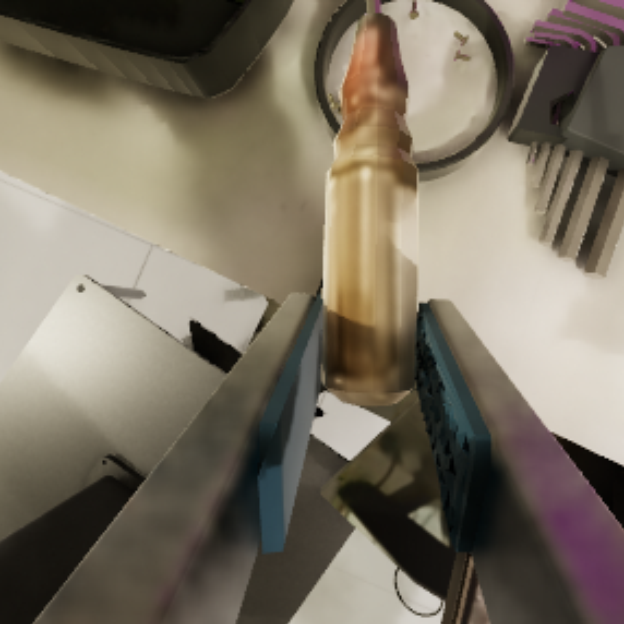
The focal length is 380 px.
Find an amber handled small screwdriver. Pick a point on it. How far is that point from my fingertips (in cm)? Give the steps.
Where the fingertips would meet: at (369, 333), depth ≈ 9.6 cm
Amber handled small screwdriver: at (365, 252), depth ≈ 7.9 cm
Ahead = object depth - fingertip depth = 7.9 - 9.6 = -1.7 cm
Right of the fingertips ≈ -0.1 cm
Down from the fingertips ≈ -1.8 cm
Straight-line distance = sqrt(ahead^2 + right^2 + down^2) = sqrt((-1.7)^2 + (-0.1)^2 + (-1.8)^2) = 2.5 cm
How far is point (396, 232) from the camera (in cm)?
8.0
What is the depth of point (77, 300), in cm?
57.9
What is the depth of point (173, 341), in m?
0.576
